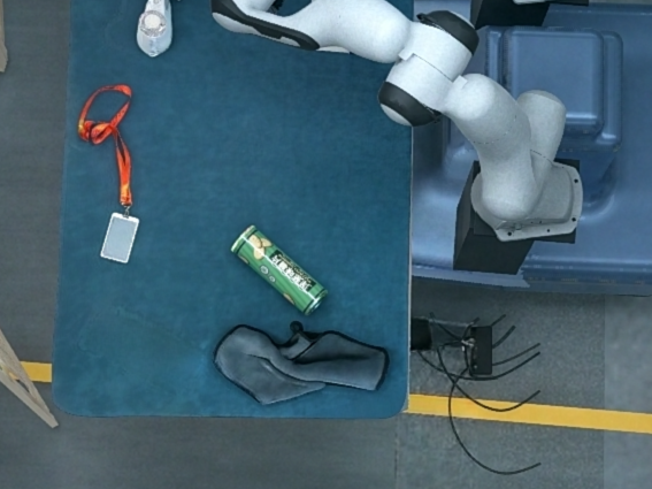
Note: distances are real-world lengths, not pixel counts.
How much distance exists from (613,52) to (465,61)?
78.0cm

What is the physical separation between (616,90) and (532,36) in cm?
21.6

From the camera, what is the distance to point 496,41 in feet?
15.42

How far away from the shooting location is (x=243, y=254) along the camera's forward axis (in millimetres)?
4500

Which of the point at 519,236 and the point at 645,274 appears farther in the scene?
the point at 645,274

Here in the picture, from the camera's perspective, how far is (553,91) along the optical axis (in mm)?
4605

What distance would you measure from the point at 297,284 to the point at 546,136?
602mm

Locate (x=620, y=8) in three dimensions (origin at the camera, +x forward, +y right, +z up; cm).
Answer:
(514.3, 66.5, 53.3)

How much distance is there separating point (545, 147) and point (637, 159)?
0.90 metres

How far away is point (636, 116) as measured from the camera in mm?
5086

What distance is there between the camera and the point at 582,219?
5.03 m

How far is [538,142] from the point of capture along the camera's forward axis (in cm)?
420.8

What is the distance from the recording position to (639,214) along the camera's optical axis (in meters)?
5.04

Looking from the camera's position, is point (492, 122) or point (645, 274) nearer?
point (492, 122)

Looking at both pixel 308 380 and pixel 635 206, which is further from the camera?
pixel 635 206

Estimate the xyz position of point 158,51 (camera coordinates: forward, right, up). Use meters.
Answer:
(4.615, -0.341, 0.392)

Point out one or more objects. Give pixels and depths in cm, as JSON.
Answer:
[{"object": "white garment steamer", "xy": [156, 35], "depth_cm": 454.1}, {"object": "badge holder", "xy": [116, 239], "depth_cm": 454.8}, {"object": "green can", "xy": [293, 289], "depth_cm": 447.6}, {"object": "orange lanyard", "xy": [125, 173], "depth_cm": 457.3}]

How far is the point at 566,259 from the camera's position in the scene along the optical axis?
5.02 meters
